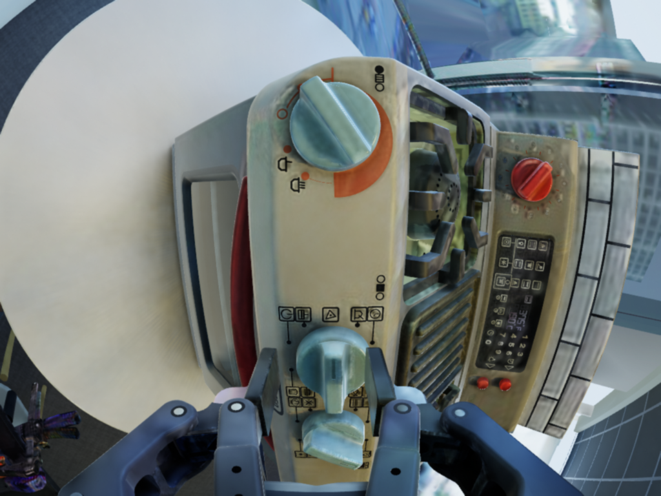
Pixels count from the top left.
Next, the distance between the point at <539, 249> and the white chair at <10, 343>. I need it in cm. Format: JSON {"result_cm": 157.2}
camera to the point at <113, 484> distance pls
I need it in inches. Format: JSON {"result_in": 1.9}
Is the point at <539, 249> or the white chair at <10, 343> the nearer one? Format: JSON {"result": "point at <539, 249>"}
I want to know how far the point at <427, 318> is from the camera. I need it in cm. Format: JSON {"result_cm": 18.5}
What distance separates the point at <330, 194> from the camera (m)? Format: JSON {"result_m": 0.140}
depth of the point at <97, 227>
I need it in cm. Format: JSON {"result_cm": 32.4}
